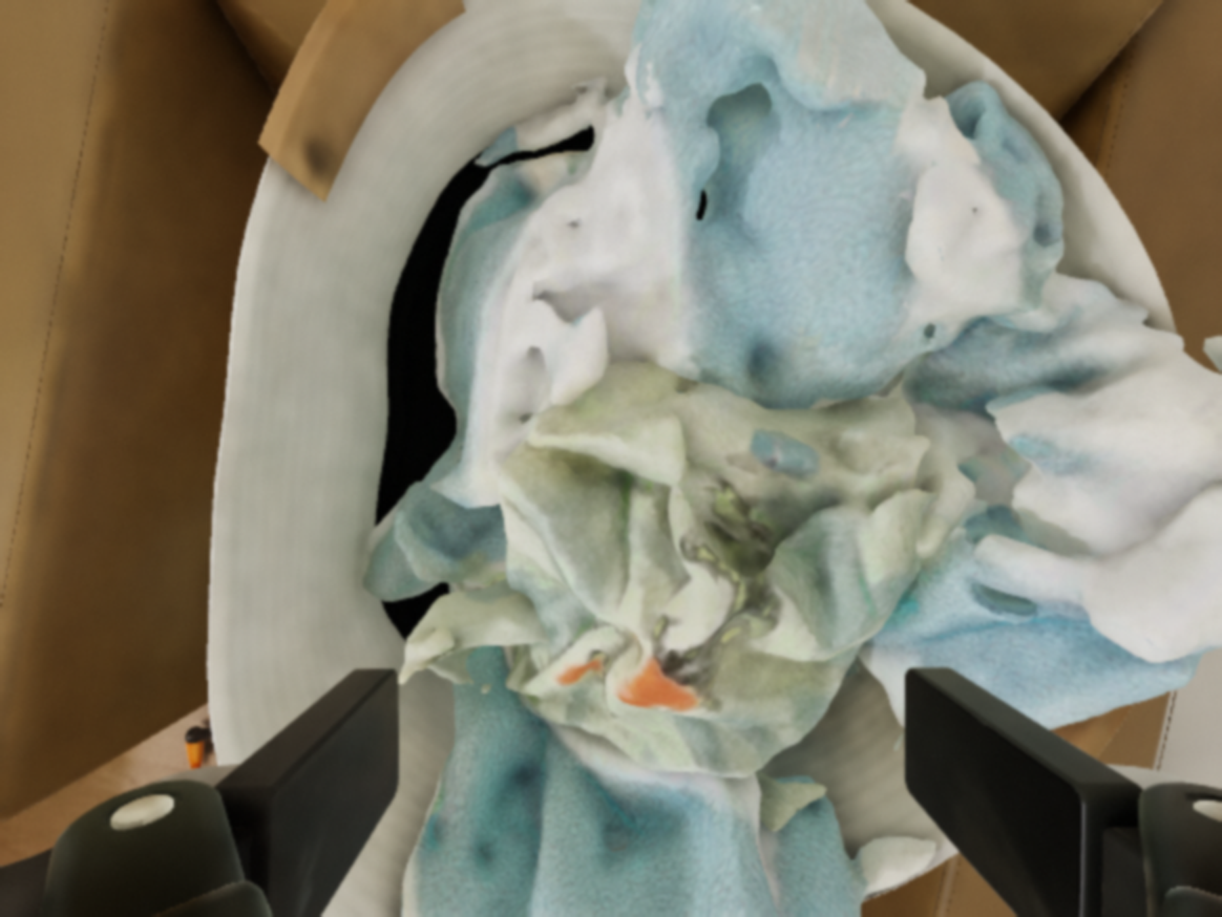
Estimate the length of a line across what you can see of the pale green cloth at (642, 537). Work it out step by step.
Actual size ≈ 14.6 cm
Edge pixels: (498, 488), (885, 621)
Apparent size = √((885 - 498)² + (621 - 488)²) = 409 px
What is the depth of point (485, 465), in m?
0.244
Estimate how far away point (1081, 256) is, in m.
0.234
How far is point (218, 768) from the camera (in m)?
0.067
